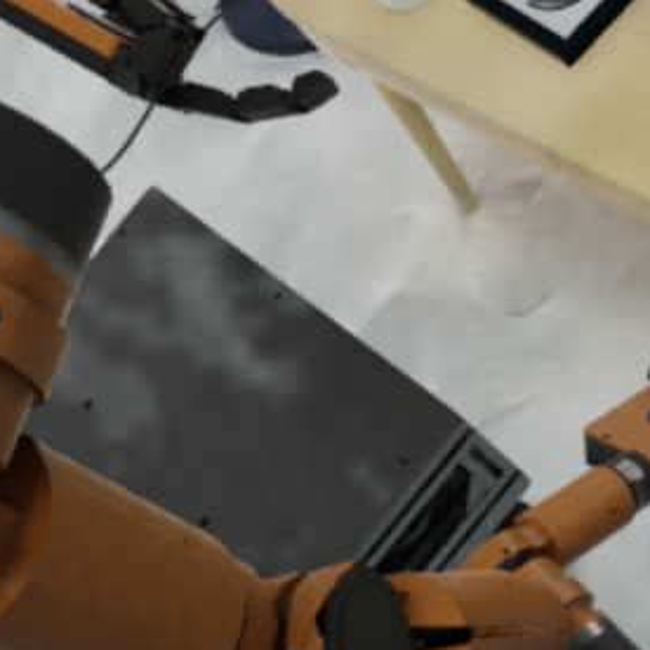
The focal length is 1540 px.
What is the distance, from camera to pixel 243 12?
2.388m

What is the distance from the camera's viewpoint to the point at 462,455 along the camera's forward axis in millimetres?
1275

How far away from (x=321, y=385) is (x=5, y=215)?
2.386ft

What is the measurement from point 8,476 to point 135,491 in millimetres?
720

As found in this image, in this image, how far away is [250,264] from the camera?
4.889 feet

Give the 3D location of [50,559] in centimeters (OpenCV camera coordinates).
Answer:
(-12.0, 10.3, 68.2)

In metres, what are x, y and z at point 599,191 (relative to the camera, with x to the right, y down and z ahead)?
(0.243, -0.118, 1.362)

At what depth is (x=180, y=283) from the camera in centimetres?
153.7

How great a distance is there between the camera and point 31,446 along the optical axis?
711 millimetres

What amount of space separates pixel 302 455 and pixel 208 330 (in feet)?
0.674

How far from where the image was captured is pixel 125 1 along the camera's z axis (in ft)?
4.221

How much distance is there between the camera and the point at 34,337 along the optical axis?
2.143 feet

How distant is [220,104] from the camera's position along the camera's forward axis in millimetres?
1323

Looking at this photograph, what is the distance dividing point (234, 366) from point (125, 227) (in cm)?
27.2

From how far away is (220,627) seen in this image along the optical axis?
771mm

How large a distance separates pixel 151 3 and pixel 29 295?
2.197 ft

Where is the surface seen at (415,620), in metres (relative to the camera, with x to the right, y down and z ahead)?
(0.052, 0.172, 0.886)

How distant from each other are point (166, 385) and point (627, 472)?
1.651 ft
